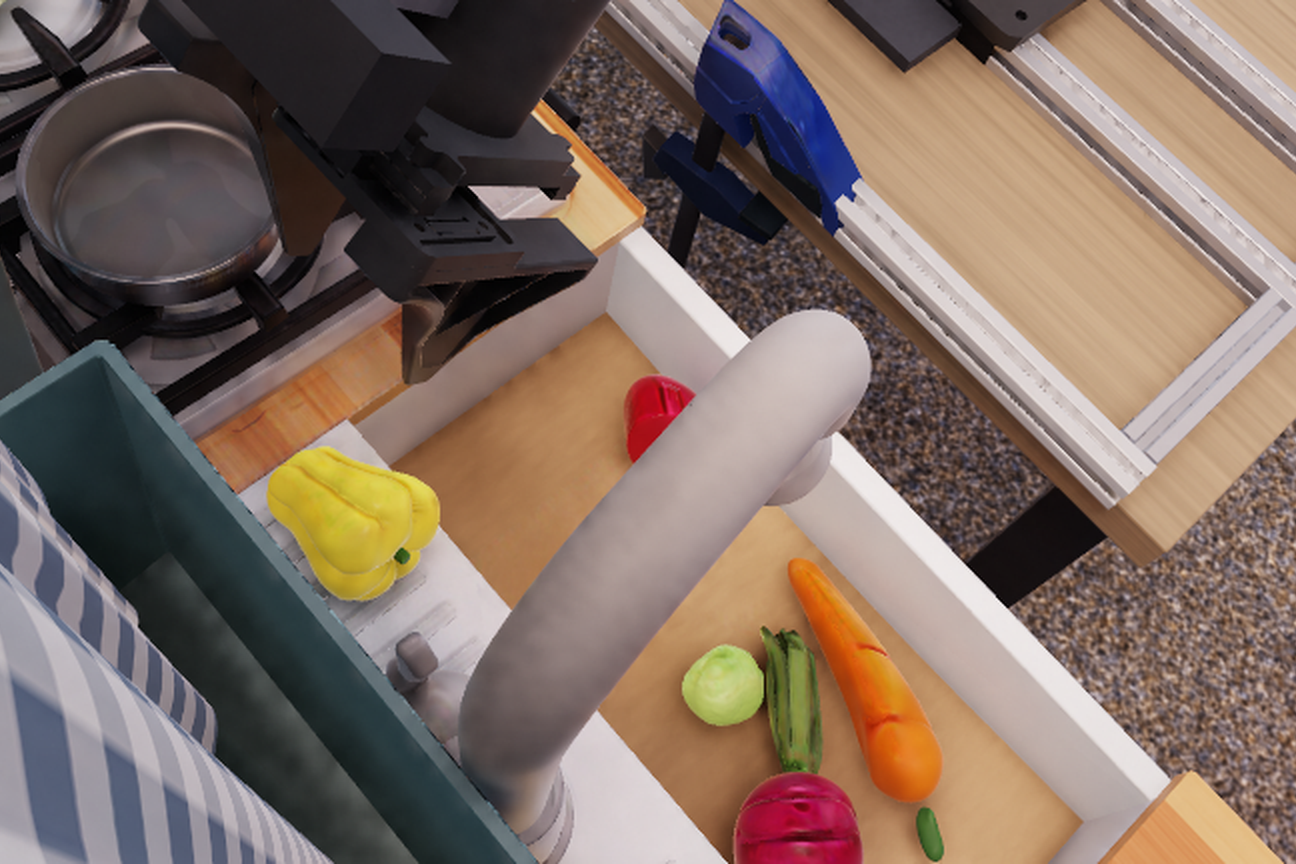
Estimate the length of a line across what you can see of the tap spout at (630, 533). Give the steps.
Actual size ≈ 2.6 cm
Endpoints: (596, 505), (694, 587)
Apparent size = √((694 − 596)² + (587 − 505)²) = 128 px
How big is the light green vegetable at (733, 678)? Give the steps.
Actual size ≈ 3.4 cm
Endpoints: (697, 715), (753, 659)
Apparent size = √((753 − 697)² + (715 − 659)²) = 79 px
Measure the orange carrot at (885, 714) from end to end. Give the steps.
Actual size ≈ 10.4 cm
Endpoints: (829, 578), (921, 801)
Apparent size = √((921 − 829)² + (801 − 578)²) = 241 px
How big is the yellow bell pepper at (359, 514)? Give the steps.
Actual size ≈ 5.7 cm
Endpoints: (312, 450), (405, 575)
Apparent size = √((405 − 312)² + (575 − 450)²) = 156 px
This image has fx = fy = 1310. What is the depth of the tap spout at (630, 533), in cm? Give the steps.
Depth = focal length × actual size / apparent size = 1310 × 2.6 / 128 = 26.6 cm
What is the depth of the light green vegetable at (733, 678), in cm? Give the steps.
Depth = focal length × actual size / apparent size = 1310 × 3.4 / 79 = 56.4 cm
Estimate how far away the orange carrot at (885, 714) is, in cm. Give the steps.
Depth = focal length × actual size / apparent size = 1310 × 10.4 / 241 = 56.5 cm
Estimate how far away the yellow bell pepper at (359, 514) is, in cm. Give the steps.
Depth = focal length × actual size / apparent size = 1310 × 5.7 / 156 = 47.9 cm
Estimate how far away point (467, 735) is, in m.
0.28
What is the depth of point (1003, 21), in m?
0.62
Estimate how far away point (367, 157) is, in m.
0.33
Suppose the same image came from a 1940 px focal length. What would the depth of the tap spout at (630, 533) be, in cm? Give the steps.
Depth = focal length × actual size / apparent size = 1940 × 2.6 / 128 = 39.4 cm
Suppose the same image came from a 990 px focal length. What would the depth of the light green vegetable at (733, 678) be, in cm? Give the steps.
Depth = focal length × actual size / apparent size = 990 × 3.4 / 79 = 42.6 cm
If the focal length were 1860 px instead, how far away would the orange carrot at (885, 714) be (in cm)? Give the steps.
Depth = focal length × actual size / apparent size = 1860 × 10.4 / 241 = 80.3 cm
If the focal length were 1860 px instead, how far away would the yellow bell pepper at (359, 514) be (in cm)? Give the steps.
Depth = focal length × actual size / apparent size = 1860 × 5.7 / 156 = 68.0 cm
